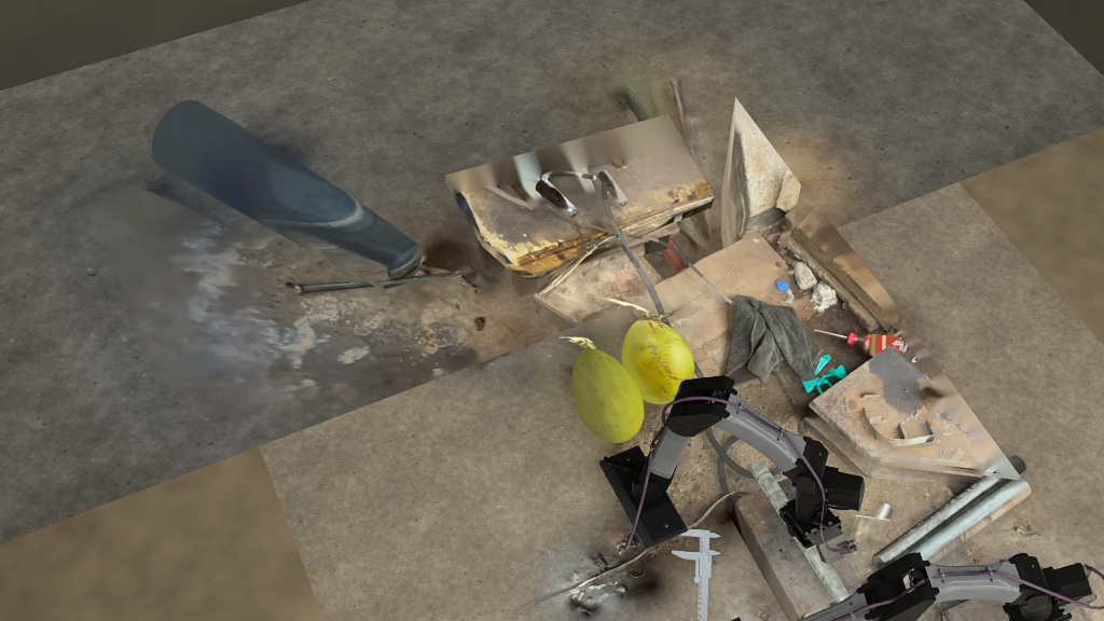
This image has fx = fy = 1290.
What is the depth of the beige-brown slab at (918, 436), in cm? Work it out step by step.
Physical size ≈ 23.4 cm
Edge pixels: (882, 464), (965, 402)
Apparent size = √((965 - 882)² + (464 - 402)²) = 104 px
Distance from the camera = focal length × physical size / apparent size = 1290 × 23.4 / 104 = 290.2 cm
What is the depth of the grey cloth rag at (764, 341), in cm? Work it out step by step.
Physical size ≈ 19.4 cm
Edge pixels: (729, 343), (810, 339)
Apparent size = √((810 - 729)² + (343 - 339)²) = 81 px
Distance from the camera = focal length × physical size / apparent size = 1290 × 19.4 / 81 = 309.0 cm
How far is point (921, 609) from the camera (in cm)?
223.2
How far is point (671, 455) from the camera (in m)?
2.543
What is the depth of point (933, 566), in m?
2.249
